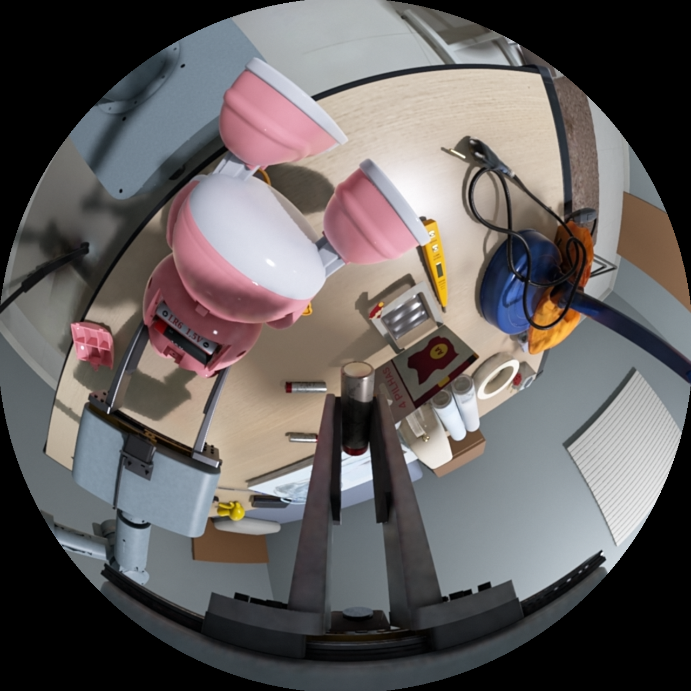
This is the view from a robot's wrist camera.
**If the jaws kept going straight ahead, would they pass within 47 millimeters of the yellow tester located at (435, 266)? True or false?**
false

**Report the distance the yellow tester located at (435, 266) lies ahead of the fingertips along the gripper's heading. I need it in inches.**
5.4

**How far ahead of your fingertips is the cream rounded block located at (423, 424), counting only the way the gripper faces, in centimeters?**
19.4

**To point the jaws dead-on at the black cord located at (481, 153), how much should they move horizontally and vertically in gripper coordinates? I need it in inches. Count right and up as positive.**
(4.4, 6.8)

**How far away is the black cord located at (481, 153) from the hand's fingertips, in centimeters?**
23.0

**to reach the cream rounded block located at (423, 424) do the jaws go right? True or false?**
true

